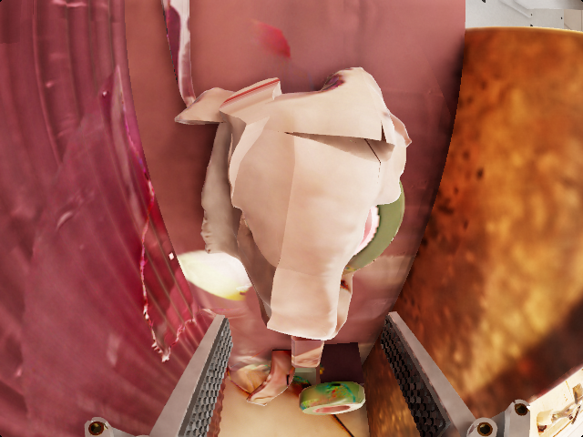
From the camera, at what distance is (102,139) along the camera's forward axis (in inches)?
4.64

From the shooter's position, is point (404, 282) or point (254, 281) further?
point (404, 282)

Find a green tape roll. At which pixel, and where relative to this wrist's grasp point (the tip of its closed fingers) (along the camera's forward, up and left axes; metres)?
(332, 391), offset (0.114, -0.150, -0.040)

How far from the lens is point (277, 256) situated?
109mm

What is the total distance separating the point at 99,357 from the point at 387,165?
0.617ft

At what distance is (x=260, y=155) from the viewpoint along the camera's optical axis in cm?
10.4

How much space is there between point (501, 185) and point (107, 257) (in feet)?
0.816

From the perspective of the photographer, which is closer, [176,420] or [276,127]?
[176,420]

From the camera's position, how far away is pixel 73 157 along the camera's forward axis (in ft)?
0.315

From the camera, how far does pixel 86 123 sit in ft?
0.339

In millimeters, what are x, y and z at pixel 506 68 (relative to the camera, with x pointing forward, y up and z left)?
(89, 88, -126)

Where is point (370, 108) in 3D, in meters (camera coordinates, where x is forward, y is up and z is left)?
(0.096, 0.047, -0.034)

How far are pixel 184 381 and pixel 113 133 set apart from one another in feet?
0.498

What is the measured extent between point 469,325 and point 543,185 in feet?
0.363

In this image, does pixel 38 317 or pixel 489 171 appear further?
pixel 489 171

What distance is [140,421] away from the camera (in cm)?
12.2

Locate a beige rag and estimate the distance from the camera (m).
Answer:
[318,229], 0.102 m

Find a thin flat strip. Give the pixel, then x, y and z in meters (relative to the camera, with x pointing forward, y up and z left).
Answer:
(180,51), at (0.121, 0.104, 0.069)

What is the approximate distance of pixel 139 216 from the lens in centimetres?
16.9

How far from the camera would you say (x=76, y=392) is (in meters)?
0.076
